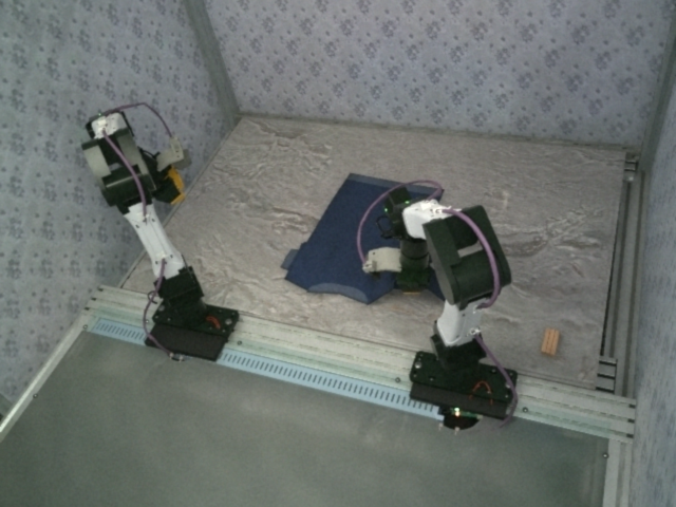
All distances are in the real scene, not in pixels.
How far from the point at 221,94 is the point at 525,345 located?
119.5 cm

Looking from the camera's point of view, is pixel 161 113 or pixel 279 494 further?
pixel 161 113

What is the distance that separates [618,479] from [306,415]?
569 millimetres

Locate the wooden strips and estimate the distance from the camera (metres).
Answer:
[549,344], 1.244 metres

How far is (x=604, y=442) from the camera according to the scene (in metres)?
1.107

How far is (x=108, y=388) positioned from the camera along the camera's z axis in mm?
1360

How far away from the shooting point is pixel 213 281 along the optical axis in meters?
1.523

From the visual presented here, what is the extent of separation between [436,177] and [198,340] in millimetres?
732

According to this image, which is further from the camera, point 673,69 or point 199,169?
point 199,169

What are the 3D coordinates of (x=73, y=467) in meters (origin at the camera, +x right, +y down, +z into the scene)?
(-0.524, 0.424, 1.246)

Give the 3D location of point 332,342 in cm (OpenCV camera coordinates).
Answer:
(-1.2, 19.1, 134.9)

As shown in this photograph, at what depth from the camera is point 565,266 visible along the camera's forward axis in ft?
4.528

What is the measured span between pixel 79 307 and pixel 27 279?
183 mm

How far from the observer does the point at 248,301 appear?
1462 millimetres

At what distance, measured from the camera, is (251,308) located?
144.6cm

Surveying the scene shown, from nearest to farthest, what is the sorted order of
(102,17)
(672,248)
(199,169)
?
(672,248), (102,17), (199,169)

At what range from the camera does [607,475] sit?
107.3 centimetres

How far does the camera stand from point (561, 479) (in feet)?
3.535
